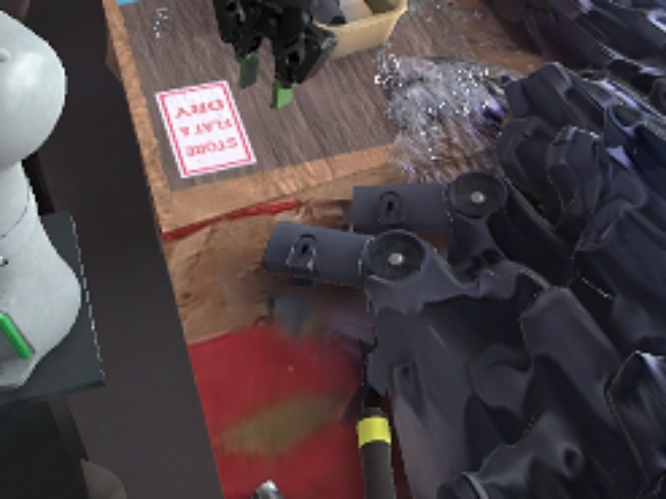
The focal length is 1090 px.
Query: depth of the surface at (651,397)
Result: 87.4cm.
Query: Does the surface at (44,244) fall at a range of less than 200cm from the camera? (yes/no)
Result: Yes.
Query: How far back from the lens is the surface at (9,98)?
Result: 75.2cm.
Query: Measure how far the surface at (459,430) and the surface at (645,79) are from each other.
Result: 51.0cm.
Query: Please tell me the depth of the surface at (421,268) as seen from the camera.
Result: 104.3cm.
Query: depth of the surface at (52,343)
Result: 105.5cm.
Query: what is distance of the surface at (645,79) to the camera
Result: 123.8cm.
Query: At what distance from the camera does the surface at (459,430) appear?
Result: 98.0cm.
